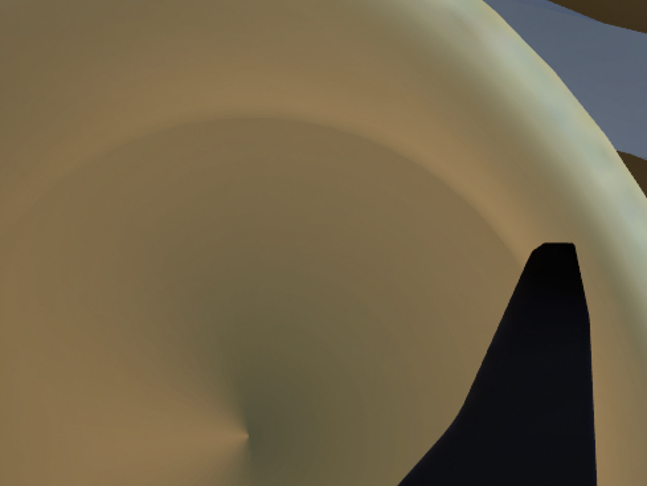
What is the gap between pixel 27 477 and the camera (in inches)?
8.72

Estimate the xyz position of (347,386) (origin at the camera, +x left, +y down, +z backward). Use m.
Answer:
(-0.004, 0.024, -0.215)

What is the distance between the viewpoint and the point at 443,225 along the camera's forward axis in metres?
0.214

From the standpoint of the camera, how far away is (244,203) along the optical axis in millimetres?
219

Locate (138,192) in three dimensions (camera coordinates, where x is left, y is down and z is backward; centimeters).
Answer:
(3.0, -0.8, -22.1)

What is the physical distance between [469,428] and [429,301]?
144 mm

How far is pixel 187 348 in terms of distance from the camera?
21.9 centimetres

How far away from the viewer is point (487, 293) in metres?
0.213

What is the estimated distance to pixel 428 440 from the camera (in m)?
0.213

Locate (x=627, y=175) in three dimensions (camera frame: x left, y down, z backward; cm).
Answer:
(-2.1, -0.5, -8.6)

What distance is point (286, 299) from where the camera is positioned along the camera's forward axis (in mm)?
217

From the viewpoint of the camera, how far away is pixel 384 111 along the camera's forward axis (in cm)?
16.9

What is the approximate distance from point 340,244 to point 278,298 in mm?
14

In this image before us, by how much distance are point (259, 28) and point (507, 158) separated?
0.037 metres

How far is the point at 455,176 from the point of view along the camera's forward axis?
18.8 centimetres
